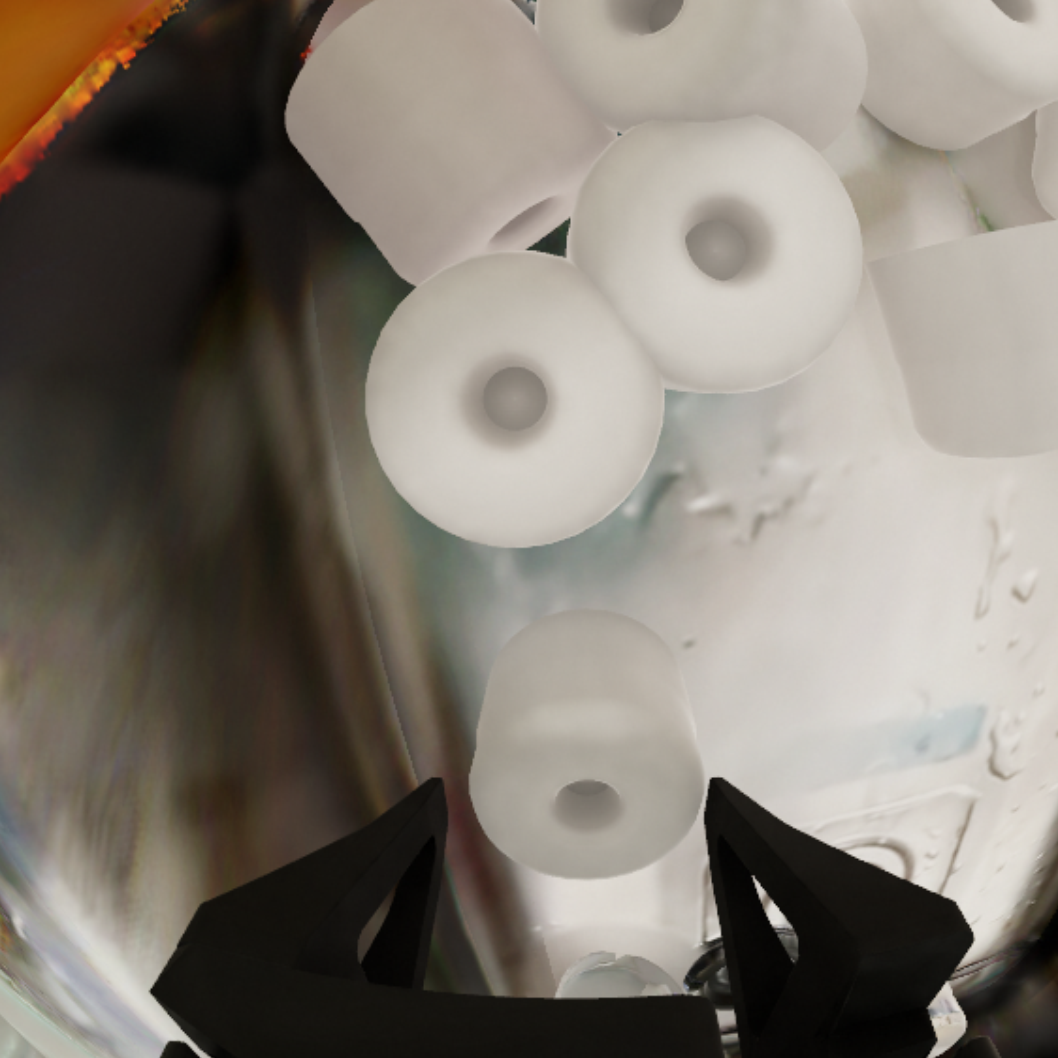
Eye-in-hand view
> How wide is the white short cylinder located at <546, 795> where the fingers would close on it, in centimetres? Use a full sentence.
A gripper closing on the white short cylinder located at <546, 795> needs an opening of about 5 centimeters.
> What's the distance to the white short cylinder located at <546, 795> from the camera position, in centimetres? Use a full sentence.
The distance from the camera to the white short cylinder located at <546, 795> comes out to 13 centimeters.
